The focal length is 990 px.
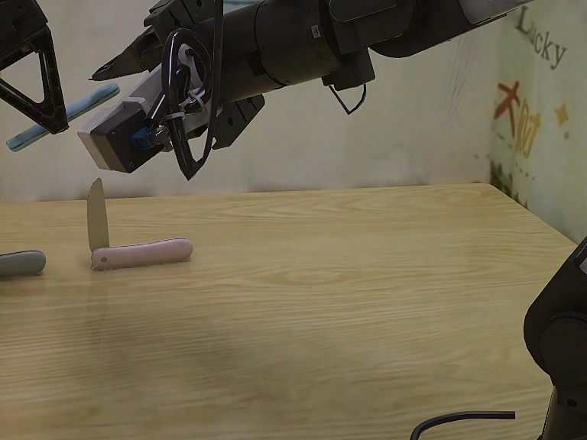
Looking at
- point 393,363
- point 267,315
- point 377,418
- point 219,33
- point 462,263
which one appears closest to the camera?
point 219,33

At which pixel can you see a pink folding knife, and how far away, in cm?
(101, 237), 85.5 cm

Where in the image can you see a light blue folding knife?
(84, 105)

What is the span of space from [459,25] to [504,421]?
0.31m

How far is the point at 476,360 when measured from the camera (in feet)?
2.57

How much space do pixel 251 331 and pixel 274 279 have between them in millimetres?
97

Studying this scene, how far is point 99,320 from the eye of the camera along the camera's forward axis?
0.79 meters

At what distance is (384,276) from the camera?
0.91 m

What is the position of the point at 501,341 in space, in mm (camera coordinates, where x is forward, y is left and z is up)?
(817, -171, -100)

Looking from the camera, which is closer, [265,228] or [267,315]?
[267,315]

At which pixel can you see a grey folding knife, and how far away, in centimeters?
(30, 261), 83.5 centimeters

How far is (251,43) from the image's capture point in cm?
61.8

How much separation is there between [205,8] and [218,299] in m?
0.27

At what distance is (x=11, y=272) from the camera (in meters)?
0.83

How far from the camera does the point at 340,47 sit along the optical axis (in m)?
0.57

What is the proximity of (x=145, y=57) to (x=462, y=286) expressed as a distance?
39.4 cm

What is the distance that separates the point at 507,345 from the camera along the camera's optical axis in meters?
0.81

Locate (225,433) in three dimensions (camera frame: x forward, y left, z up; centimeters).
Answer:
(66.5, 4.6, -14.3)

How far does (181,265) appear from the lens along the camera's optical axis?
88.7 centimetres

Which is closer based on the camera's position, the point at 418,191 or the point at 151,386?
the point at 151,386
